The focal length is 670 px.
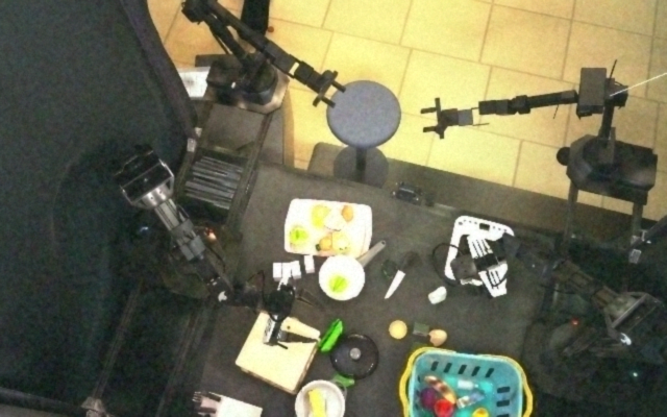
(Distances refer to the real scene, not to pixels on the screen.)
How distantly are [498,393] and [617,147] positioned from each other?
702 millimetres

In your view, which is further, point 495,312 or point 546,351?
point 495,312

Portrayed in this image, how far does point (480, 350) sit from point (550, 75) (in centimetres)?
156.2

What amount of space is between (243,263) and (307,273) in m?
0.171

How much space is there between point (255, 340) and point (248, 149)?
558 millimetres

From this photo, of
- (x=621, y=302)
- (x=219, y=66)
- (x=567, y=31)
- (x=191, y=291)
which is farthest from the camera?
(x=567, y=31)

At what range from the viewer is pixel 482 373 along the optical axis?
159.0cm

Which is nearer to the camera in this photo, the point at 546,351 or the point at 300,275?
the point at 546,351

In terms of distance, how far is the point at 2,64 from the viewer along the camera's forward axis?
102.4 centimetres

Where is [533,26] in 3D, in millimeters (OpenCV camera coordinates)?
(861, -784, 2884)

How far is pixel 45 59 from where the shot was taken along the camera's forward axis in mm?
1118

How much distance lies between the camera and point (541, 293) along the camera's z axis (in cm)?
169.4

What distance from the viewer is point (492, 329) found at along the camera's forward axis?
1663 mm

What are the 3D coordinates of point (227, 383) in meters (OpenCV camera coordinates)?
(-0.258, 0.425, 1.629)

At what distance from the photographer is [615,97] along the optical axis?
4.834 ft

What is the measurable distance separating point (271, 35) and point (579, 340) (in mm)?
1929

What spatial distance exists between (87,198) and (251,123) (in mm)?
761

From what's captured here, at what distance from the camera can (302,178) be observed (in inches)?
71.61

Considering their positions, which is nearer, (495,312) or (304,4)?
(495,312)

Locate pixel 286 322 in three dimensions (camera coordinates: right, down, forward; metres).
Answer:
(-0.111, 0.268, 1.568)

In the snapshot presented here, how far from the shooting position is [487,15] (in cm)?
291.0

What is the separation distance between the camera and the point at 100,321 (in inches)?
65.33

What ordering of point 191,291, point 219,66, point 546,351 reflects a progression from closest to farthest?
point 546,351
point 191,291
point 219,66
